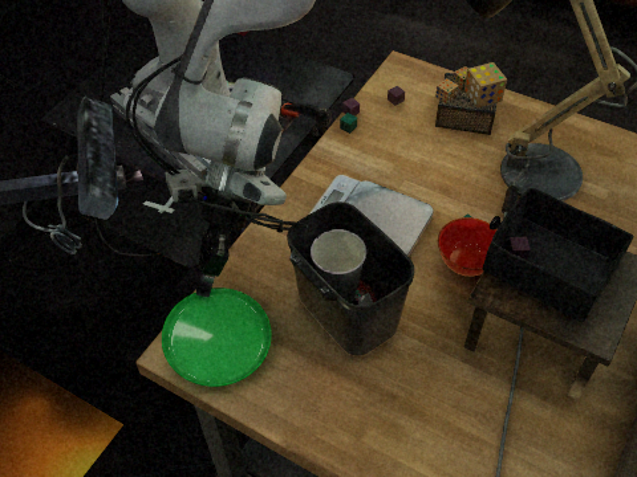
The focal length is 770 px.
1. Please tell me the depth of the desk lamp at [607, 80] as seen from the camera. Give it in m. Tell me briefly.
Around 1.28 metres.
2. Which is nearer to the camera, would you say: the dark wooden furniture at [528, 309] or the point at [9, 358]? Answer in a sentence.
Pretty sure it's the dark wooden furniture at [528, 309].
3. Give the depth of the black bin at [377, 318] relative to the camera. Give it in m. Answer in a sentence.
The depth is 1.15 metres.
